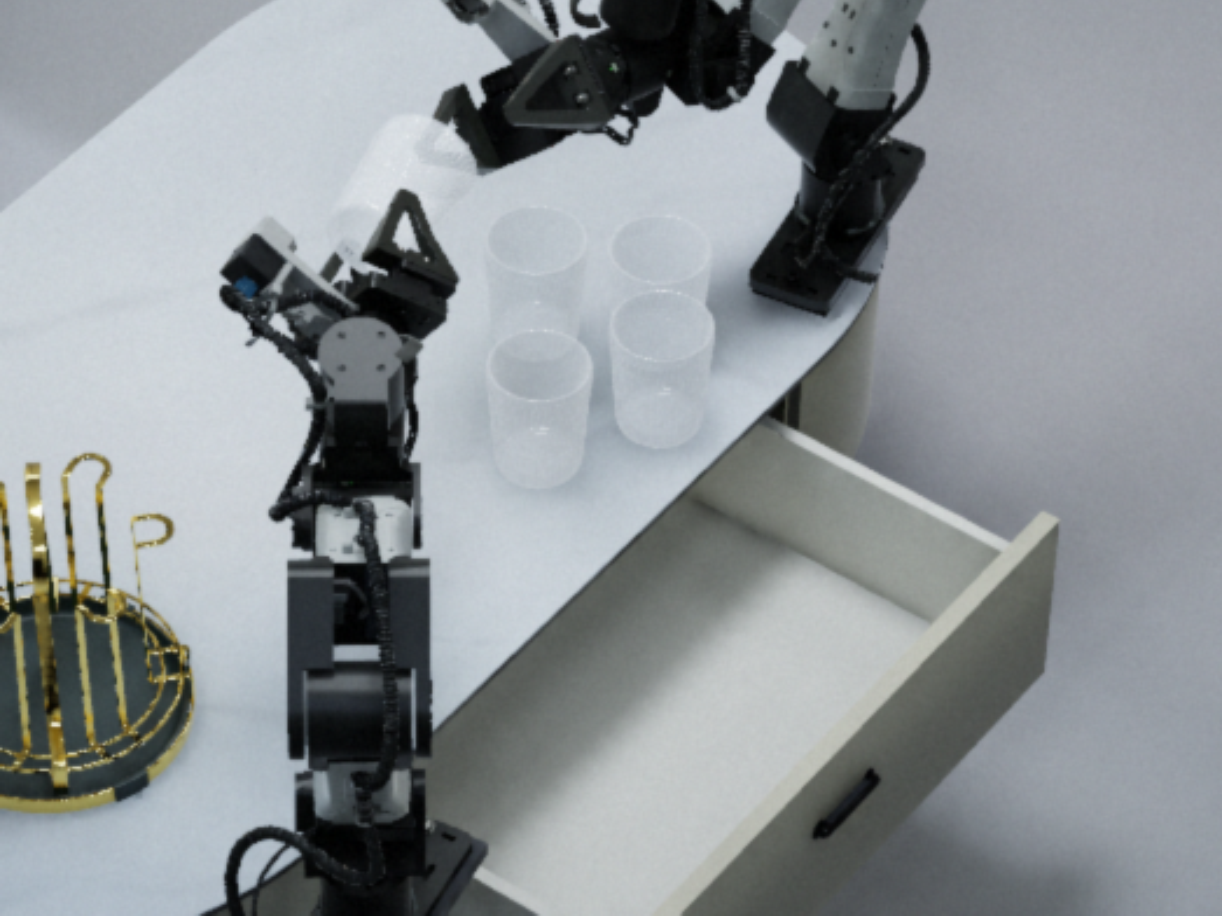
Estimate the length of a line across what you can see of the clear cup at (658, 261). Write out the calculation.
Real size ≈ 7.9 cm
Opposite edges: (607, 265), (712, 257)
Size in the image = √((712 − 607)² + (265 − 257)²) = 105 px
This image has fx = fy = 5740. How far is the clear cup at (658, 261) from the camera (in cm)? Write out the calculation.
Distance from the camera = focal length × real size ÷ size in the image = 5740 × 7.9 ÷ 105 = 431.9 cm
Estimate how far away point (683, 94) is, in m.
4.23
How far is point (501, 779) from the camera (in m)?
4.29
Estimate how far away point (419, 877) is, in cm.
397.4
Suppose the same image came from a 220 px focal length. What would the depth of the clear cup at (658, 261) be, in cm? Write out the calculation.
Distance from the camera = focal length × real size ÷ size in the image = 220 × 7.9 ÷ 105 = 16.6 cm
